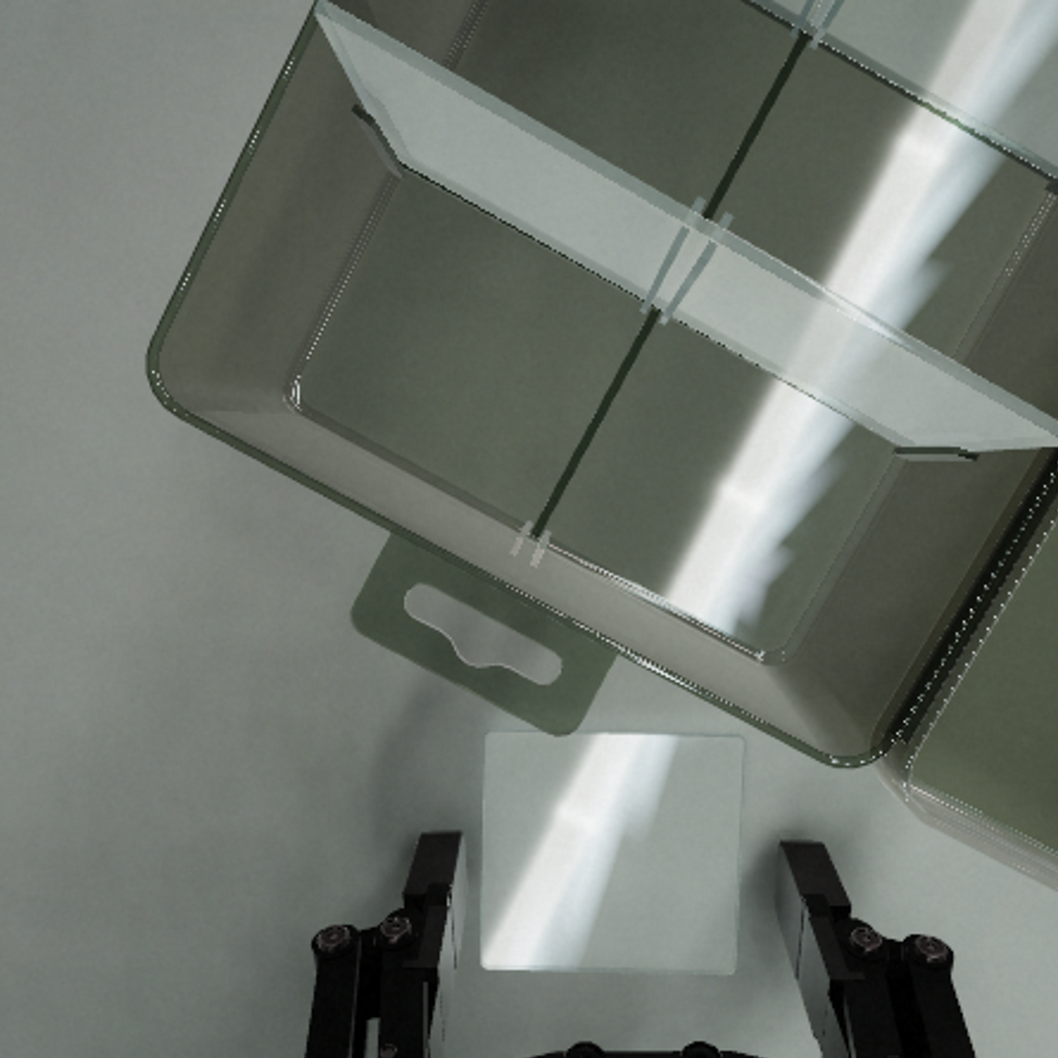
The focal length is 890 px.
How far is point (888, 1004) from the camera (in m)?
0.14
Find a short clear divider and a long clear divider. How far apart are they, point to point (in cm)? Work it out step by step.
Short clear divider: pixel (647, 878), depth ≈ 17.6 cm
Long clear divider: pixel (590, 234), depth ≈ 13.9 cm
Gap in the image plane ≈ 11.4 cm
Depth gap = 17.6 - 13.9 = 3.7 cm
Straight-line distance = √(gap in the image plane² + depth gap²) = √(11.4² + 3.7²) = 12.0 cm
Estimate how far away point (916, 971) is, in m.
0.14
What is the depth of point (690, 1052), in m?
0.12
